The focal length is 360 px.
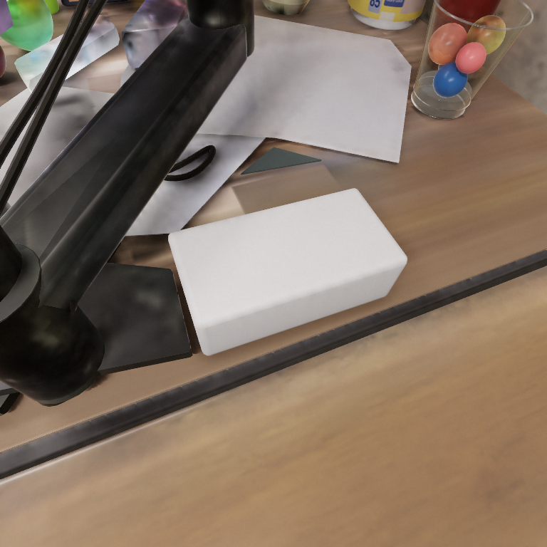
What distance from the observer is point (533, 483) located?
156mm

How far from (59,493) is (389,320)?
0.699ft

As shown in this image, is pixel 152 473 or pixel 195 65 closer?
pixel 152 473

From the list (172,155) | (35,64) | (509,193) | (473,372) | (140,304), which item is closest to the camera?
(473,372)

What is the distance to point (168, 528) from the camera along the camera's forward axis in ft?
0.459

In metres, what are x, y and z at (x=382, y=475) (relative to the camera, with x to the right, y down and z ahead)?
(0.047, 0.088, 0.155)

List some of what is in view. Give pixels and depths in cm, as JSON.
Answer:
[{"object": "white box", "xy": [314, 251], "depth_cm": 22.4}]

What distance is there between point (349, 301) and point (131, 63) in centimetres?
37.8

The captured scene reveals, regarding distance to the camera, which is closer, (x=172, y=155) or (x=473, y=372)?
(x=473, y=372)

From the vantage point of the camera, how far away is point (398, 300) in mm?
265

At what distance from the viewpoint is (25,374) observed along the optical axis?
6.54 inches

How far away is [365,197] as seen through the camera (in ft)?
1.064

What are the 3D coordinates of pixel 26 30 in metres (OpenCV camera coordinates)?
(-0.274, -0.269, 0.395)

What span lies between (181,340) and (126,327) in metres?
0.036

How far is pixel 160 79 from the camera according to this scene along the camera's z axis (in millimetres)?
218

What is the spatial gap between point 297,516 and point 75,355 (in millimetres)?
131

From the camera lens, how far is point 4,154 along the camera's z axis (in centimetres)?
22.0

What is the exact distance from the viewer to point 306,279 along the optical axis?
21.2 centimetres
